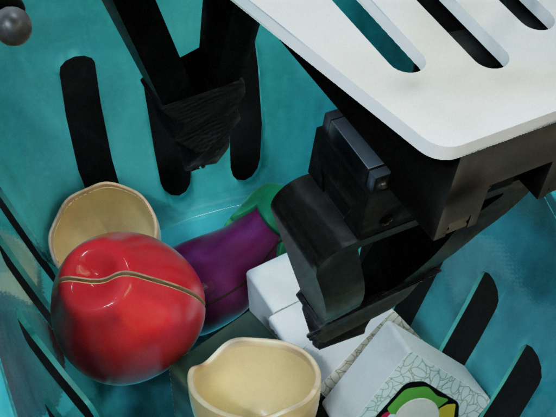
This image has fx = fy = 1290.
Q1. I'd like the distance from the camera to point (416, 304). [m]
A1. 0.519 m, roughly.

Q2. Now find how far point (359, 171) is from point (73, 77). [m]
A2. Estimated: 0.371 m.

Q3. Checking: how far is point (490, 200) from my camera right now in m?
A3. Roughly 0.272 m from the viewpoint.

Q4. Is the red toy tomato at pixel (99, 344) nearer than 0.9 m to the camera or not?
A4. Yes.

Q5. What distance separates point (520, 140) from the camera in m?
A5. Close to 0.223 m.

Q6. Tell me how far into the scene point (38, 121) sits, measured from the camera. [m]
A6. Its depth is about 0.487 m.

